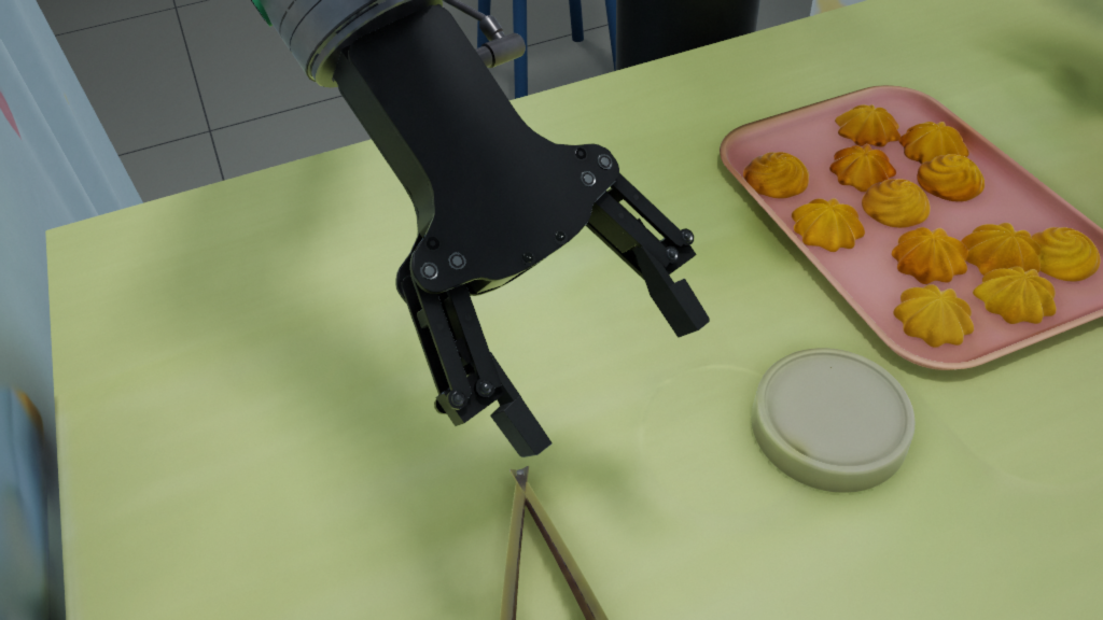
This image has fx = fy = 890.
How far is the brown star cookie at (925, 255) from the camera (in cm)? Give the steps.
Actual size ≈ 4.3 cm
Edge pixels: (891, 253), (966, 258)
Size in the image = √((966 - 891)² + (258 - 253)²) = 75 px
Depth = focal length · actual size / size in the image = 890 · 4.3 / 75 = 51.0 cm
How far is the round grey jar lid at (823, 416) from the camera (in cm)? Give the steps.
Actual size ≈ 7.7 cm
Edge pixels: (756, 394), (910, 445)
Size in the image = √((910 - 756)² + (445 - 394)²) = 162 px
Depth = focal length · actual size / size in the image = 890 · 7.7 / 162 = 42.3 cm
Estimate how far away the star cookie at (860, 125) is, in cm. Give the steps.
Actual size ≈ 4.2 cm
Edge pixels: (838, 125), (899, 125)
Size in the image = 899 - 838 = 61 px
Depth = focal length · actual size / size in the image = 890 · 4.2 / 61 = 61.3 cm
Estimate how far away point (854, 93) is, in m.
0.644
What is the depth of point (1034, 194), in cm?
57.0
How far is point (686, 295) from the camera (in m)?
0.329
